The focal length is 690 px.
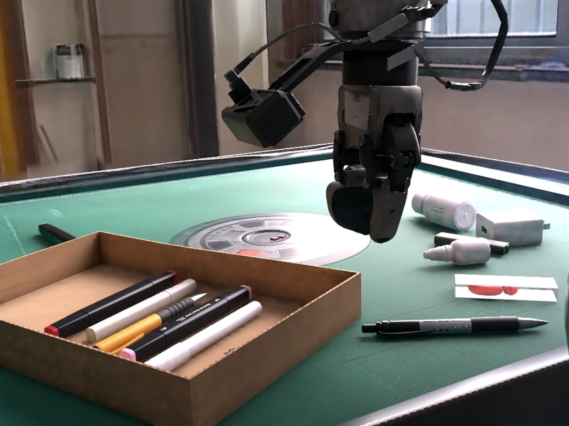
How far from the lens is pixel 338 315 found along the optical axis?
0.558 metres

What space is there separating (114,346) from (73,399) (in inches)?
2.63

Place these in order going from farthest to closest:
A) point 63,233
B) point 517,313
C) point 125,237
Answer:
1. point 63,233
2. point 125,237
3. point 517,313

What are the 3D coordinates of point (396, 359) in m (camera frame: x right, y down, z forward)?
(0.084, 0.110, 0.515)

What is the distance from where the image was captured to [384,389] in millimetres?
473

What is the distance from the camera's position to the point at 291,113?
45.4cm

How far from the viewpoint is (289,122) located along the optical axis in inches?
17.89

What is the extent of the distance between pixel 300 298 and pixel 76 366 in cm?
21.8

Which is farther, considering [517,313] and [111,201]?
[111,201]

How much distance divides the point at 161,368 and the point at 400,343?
187 millimetres

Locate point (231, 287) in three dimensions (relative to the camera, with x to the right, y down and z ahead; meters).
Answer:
(-0.051, 0.071, 0.661)

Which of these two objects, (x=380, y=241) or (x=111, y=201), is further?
(x=111, y=201)

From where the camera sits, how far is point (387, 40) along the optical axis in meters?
0.504

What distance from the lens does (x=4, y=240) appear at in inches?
34.14

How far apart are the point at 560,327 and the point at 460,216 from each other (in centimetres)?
27.9

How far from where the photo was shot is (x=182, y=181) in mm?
1179

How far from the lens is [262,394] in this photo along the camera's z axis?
18.59 inches
